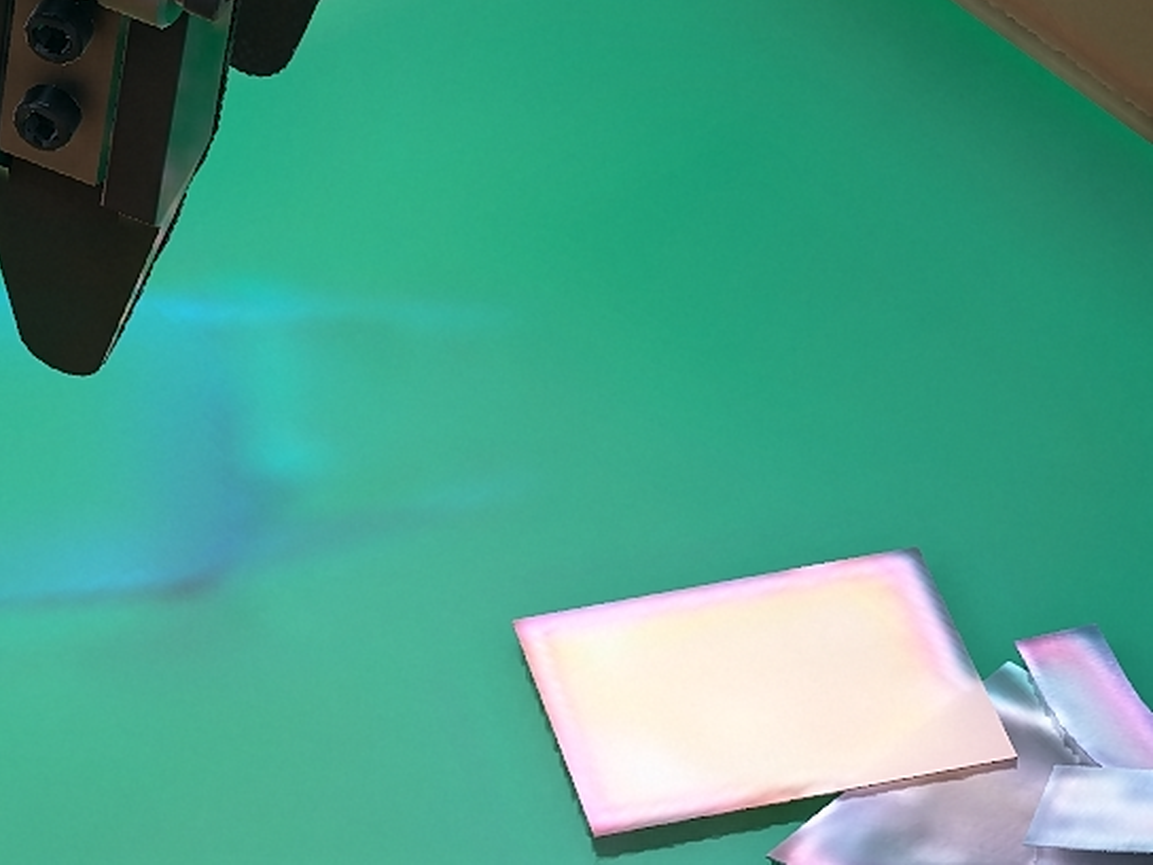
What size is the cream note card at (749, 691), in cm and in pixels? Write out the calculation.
True size ~ 5.4 cm
Opposite edges: (553, 729), (968, 650)
Size in pixels = sqrt((968 - 553)**2 + (729 - 650)**2) = 422 px
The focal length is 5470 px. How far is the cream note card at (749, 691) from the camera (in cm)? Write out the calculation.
Depth = focal length * true size / size in pixels = 5470 * 5.4 / 422 = 70.0 cm
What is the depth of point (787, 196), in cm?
76.8
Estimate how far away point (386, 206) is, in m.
0.768
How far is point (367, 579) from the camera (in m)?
0.710
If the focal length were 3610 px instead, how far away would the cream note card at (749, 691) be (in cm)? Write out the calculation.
Depth = focal length * true size / size in pixels = 3610 * 5.4 / 422 = 46.2 cm
